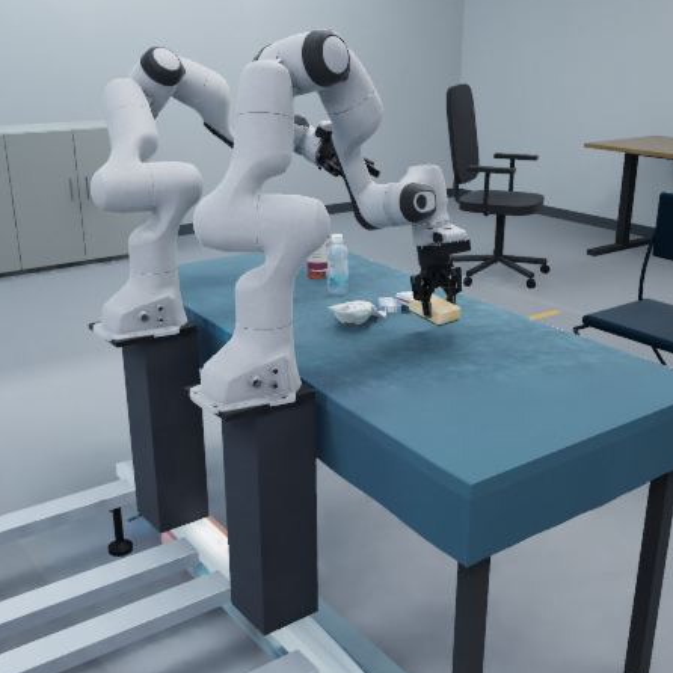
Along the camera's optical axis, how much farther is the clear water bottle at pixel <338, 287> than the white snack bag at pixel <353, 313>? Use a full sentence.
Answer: The clear water bottle at pixel <338, 287> is more remote from the camera than the white snack bag at pixel <353, 313> by 0.32 m.
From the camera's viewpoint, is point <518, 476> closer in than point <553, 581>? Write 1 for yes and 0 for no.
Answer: 1
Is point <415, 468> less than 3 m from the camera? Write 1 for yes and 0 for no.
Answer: 1
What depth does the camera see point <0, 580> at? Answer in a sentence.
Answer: The distance between the camera and point <0, 580> comes out to 2.37 m.
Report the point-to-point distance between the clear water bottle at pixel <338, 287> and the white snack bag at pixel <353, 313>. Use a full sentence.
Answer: The clear water bottle at pixel <338, 287> and the white snack bag at pixel <353, 313> sit about 0.33 m from each other.
